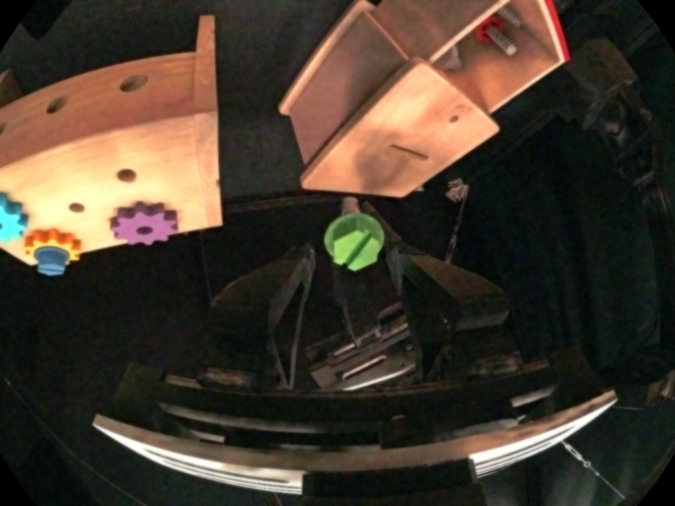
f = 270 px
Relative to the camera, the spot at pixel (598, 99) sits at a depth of 17 cm.
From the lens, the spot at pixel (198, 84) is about 11 cm away.
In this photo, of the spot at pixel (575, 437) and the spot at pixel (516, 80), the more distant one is the spot at pixel (575, 437).
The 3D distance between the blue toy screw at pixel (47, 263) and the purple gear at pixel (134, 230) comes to 8 cm.
